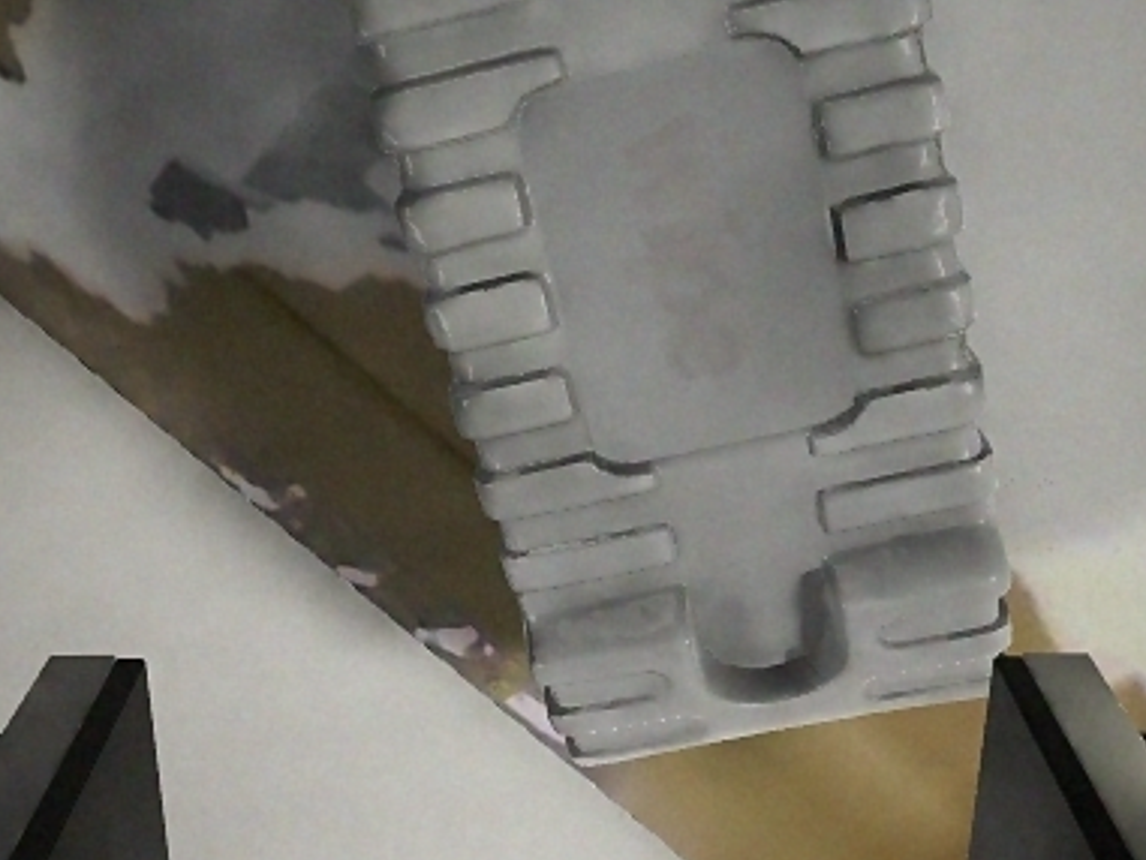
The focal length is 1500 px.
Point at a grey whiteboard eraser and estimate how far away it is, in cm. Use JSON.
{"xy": [681, 314], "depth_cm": 15.2}
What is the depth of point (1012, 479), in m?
0.22
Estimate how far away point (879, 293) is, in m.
0.15
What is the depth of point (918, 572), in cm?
16.6
